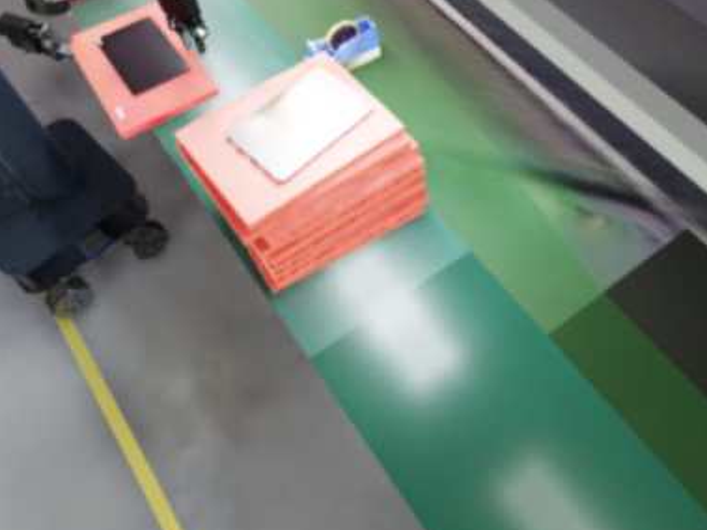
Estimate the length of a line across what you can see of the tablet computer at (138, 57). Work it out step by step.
Actual size ≈ 16.8 cm
Edge pixels: (117, 72), (167, 37)
Size in the image = √((167 − 117)² + (72 − 37)²) = 61 px
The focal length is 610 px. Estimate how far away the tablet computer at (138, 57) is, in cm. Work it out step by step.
Distance = focal length × actual size / size in the image = 610 × 16.8 / 61 = 168.0 cm
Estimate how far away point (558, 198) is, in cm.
145.4
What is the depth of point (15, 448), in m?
1.882
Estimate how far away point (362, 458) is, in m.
1.869
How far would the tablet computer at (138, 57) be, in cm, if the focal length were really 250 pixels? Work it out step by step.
Distance = focal length × actual size / size in the image = 250 × 16.8 / 61 = 68.9 cm
